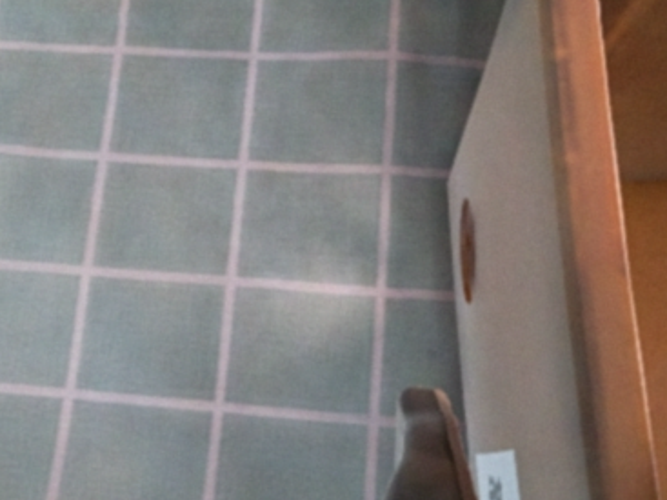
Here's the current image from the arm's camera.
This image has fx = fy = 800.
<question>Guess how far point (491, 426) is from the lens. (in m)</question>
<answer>Looks like 0.194 m.</answer>
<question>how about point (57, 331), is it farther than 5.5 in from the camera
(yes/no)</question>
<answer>Yes.</answer>
